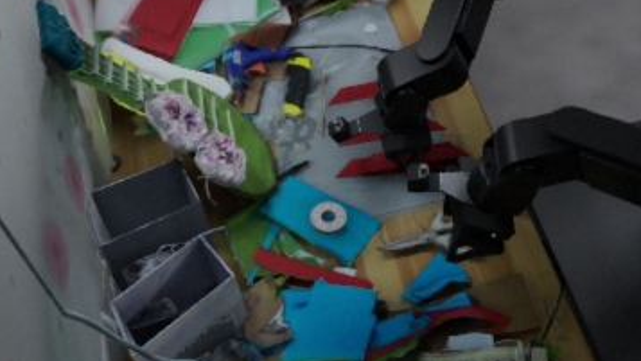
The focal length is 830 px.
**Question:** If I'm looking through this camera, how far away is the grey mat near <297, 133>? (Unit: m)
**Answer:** 1.33

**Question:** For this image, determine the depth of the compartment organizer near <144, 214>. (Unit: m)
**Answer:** 1.21

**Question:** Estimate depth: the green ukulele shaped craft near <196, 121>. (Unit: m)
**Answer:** 1.13

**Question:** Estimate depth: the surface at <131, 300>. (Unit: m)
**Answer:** 1.05

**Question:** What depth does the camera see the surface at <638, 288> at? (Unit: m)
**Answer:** 1.61

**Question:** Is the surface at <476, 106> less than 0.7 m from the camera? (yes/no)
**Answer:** No

